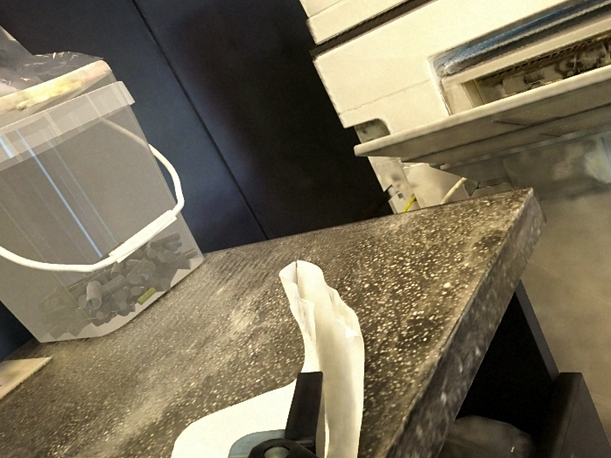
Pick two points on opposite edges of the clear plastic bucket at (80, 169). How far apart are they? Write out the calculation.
True size ≈ 23.3 cm
Opposite edges: (3, 113), (126, 324)
Size in pixels = √((126 - 3)² + (324 - 113)²) = 244 px
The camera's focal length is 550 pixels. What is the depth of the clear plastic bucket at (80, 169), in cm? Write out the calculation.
Distance = focal length × true size / size in pixels = 550 × 23.3 / 244 = 52.5 cm
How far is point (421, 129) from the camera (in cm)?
48.1
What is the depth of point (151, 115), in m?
0.90
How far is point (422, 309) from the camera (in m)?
0.34
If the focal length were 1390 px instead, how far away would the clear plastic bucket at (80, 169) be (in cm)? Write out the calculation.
Distance = focal length × true size / size in pixels = 1390 × 23.3 / 244 = 132.7 cm
